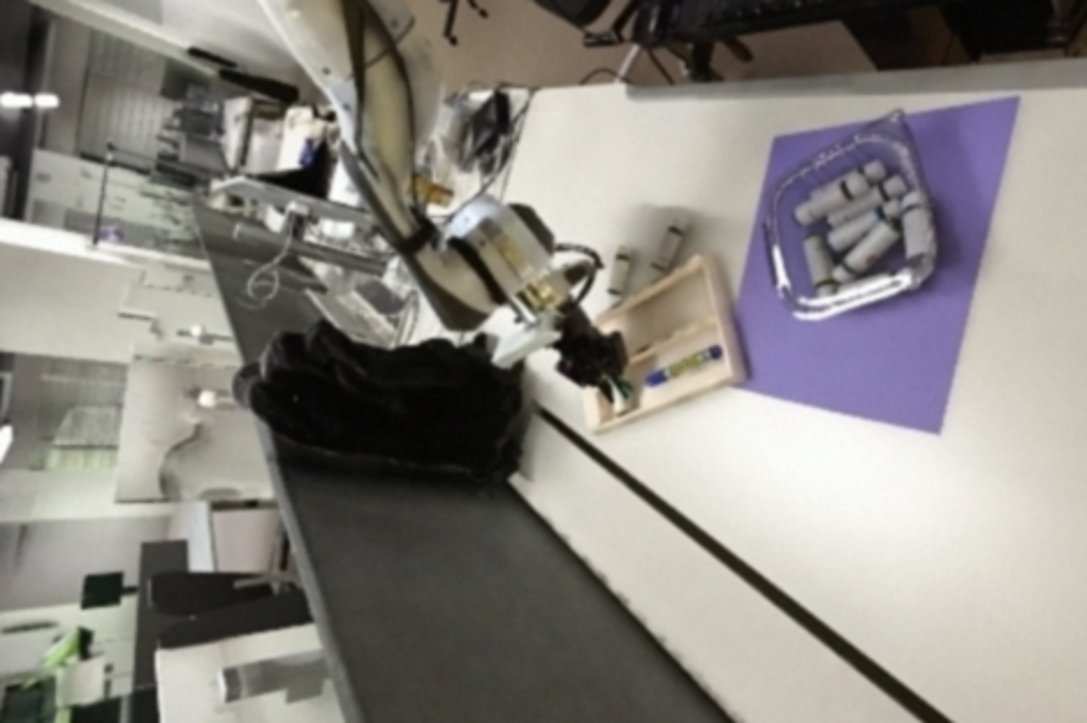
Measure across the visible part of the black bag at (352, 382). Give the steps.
Real span ≈ 47.7 cm
Edges: (250, 363), (516, 413)
Span in the image = sqrt((516 - 250)^2 + (413 - 363)^2) = 271 px
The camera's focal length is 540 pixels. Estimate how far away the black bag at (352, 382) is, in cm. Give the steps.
Distance = focal length * real span / span in the image = 540 * 47.7 / 271 = 95.0 cm
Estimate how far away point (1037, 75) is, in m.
0.508
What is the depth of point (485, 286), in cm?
64.5
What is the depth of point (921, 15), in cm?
73.2
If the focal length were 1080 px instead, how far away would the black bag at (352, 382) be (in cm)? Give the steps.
Distance = focal length * real span / span in the image = 1080 * 47.7 / 271 = 190.1 cm
